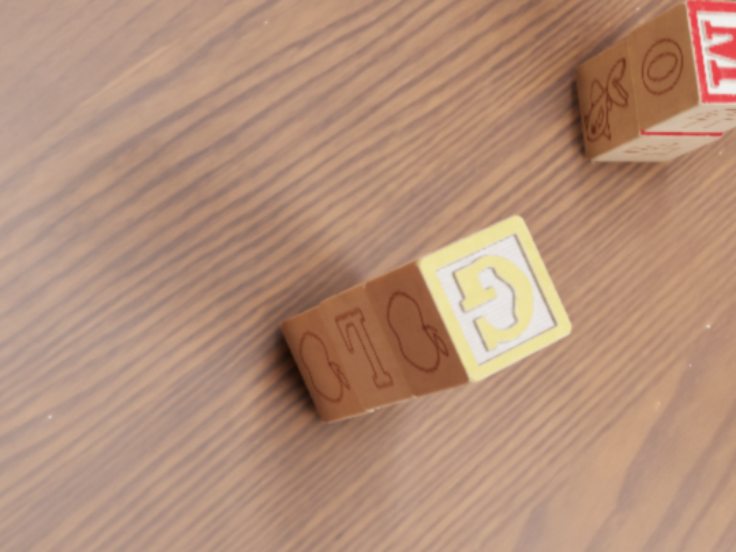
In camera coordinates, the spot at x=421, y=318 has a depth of thirty-six centimetres.
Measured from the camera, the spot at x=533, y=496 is forty-six centimetres away.
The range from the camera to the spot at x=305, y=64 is forty-five centimetres.
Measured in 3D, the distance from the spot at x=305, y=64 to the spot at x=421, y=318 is twelve centimetres.
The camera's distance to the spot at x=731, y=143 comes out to fifty-one centimetres.
